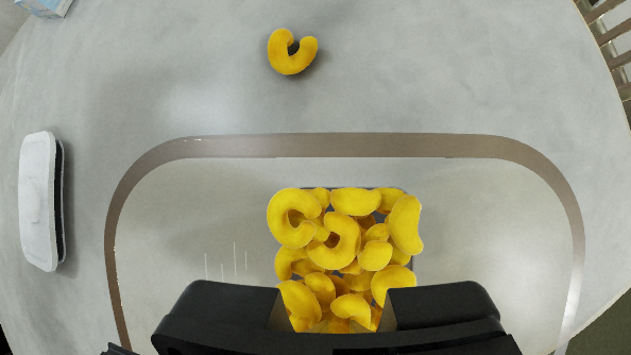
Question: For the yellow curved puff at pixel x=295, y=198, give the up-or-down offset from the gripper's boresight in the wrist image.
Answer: Up: 3 inches.

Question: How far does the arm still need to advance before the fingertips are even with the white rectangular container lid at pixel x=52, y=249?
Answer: 1 inch.

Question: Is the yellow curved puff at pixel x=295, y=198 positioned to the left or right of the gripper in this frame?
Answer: Left.

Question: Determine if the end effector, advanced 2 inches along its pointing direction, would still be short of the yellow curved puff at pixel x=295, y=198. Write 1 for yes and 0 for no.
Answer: 0

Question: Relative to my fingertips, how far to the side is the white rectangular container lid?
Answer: Left: 12 inches.

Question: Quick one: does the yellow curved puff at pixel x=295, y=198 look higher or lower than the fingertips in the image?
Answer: The yellow curved puff at pixel x=295, y=198 is higher in the image.

